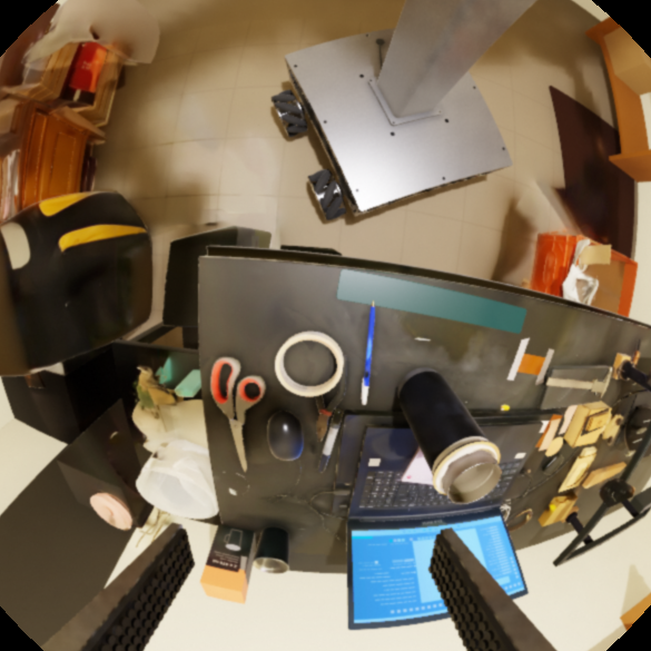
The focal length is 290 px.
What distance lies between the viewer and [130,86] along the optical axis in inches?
33.94

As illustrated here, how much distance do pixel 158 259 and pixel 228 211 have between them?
0.382 m

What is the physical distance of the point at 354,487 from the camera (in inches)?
18.27

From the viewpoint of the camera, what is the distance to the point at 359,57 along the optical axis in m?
0.628

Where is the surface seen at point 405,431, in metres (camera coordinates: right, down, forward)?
(0.126, 0.166, 0.428)

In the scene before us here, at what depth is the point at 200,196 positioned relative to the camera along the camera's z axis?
1046mm

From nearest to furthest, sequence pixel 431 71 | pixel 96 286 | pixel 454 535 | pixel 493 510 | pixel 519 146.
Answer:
pixel 454 535, pixel 431 71, pixel 493 510, pixel 96 286, pixel 519 146

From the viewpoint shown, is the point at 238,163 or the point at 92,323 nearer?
the point at 92,323

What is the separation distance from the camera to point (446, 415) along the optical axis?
0.998 feet

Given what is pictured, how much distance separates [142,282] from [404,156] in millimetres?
1112

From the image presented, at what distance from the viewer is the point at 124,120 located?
0.918m

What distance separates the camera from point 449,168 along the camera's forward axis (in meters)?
0.729

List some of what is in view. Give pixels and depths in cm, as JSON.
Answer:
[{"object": "black tumbler", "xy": [436, 411], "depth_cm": 31.9}, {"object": "blue pen", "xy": [372, 321], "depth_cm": 40.5}, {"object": "white plastic bag", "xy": [186, 487], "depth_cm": 63.1}, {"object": "black bag", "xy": [98, 276], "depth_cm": 84.5}]

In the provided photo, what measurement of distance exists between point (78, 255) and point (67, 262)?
1.91 inches

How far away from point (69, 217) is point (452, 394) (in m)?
1.214

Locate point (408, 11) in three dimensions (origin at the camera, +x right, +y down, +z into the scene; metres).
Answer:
(0.156, -0.590, 0.304)

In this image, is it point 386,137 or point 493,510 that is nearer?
point 493,510

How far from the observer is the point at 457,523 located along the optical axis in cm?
47.3
